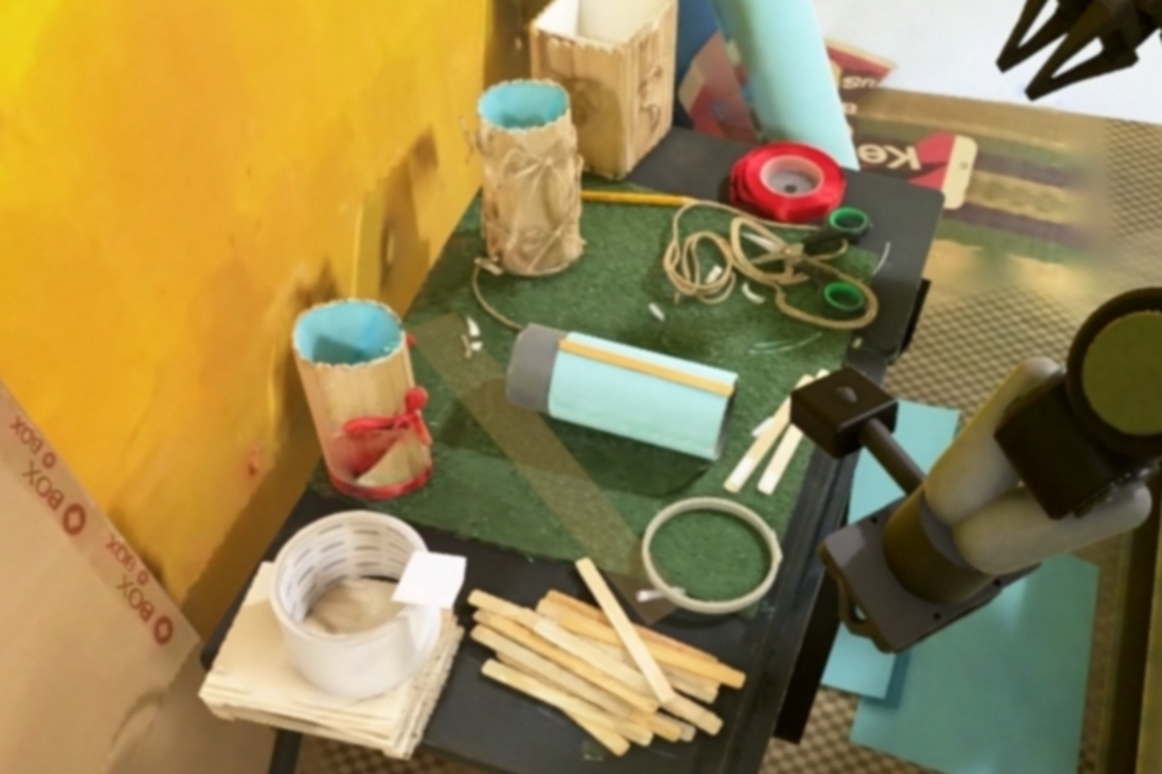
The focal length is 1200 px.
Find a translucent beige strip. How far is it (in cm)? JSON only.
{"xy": [623, 568], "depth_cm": 84.2}
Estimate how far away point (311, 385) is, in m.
0.789
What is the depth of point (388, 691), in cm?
75.4
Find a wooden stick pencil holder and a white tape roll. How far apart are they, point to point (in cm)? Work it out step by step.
Wooden stick pencil holder: at (368, 372), depth ≈ 77.5 cm
White tape roll: at (391, 645), depth ≈ 72.1 cm
Difference across the image ≈ 17.4 cm
Depth difference = 77.5 - 72.1 = 5.4 cm
Distance = √(difference across the image² + depth difference²) = √(17.4² + 5.4²) = 18.2 cm
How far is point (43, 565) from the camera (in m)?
0.700
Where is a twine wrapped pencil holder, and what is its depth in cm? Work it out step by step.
Position in the image: (522, 185)
Edge pixels: (481, 207), (580, 200)
Size in the image = √((580 - 481)² + (207 - 200)²) = 99 px
Physical size ≈ 8.1 cm
Distance = focal length × physical size / size in the image = 1200 × 8.1 / 99 = 98.2 cm
